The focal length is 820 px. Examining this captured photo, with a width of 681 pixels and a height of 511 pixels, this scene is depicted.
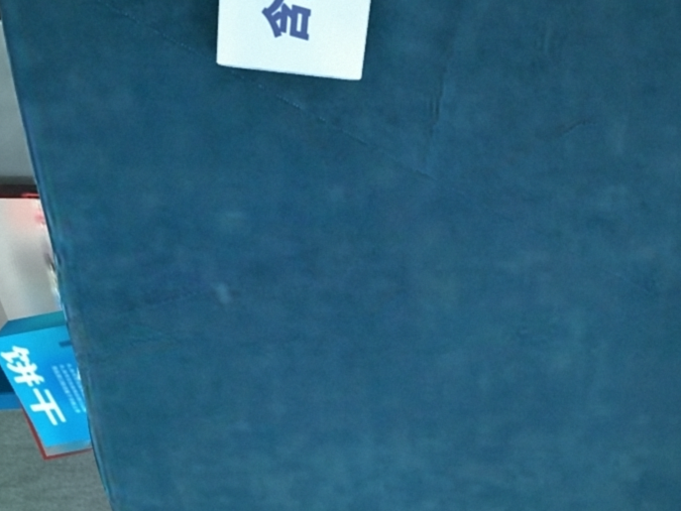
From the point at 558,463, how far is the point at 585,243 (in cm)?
13.5

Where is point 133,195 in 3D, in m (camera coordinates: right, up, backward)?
(-0.096, 0.028, -0.381)

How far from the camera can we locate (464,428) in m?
0.441

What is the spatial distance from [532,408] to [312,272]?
0.141m

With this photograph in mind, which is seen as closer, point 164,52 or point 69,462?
point 164,52

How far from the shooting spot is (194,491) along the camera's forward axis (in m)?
0.461

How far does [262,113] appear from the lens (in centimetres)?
36.3

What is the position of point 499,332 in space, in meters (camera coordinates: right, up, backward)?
(0.080, -0.039, -0.414)

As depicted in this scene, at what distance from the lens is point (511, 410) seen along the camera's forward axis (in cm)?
43.5

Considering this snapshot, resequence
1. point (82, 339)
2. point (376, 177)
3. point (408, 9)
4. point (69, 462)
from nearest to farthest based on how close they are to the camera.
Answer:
point (408, 9), point (376, 177), point (82, 339), point (69, 462)

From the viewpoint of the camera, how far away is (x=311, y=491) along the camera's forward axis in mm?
461

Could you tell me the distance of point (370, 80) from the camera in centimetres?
35.6

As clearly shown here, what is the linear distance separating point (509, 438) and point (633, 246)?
0.411 feet

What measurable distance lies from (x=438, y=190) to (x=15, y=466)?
1193 millimetres

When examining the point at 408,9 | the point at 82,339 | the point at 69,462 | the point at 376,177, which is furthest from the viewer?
the point at 69,462

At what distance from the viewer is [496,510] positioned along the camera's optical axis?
467 millimetres

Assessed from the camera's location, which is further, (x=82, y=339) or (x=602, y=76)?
(x=82, y=339)

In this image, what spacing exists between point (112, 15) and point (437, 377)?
0.234 metres

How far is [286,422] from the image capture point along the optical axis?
439 mm

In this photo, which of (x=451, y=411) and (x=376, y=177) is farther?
(x=451, y=411)

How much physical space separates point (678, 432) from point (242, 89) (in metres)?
0.293

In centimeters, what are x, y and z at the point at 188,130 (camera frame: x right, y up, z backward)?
(-6.8, 5.6, -36.7)

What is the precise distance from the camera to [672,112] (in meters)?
0.363
